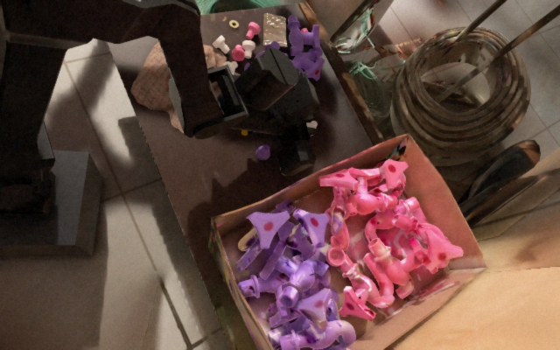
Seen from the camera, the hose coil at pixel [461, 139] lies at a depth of 778 millimeters.
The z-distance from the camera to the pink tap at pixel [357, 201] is 450 millimeters.
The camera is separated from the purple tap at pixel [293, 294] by 374 millimeters.
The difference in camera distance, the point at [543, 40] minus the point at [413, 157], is 718 millimeters.
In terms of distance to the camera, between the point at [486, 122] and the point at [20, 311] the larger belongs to the point at [486, 122].
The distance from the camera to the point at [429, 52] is 829 millimeters.
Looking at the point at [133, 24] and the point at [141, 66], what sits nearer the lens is the point at [133, 24].
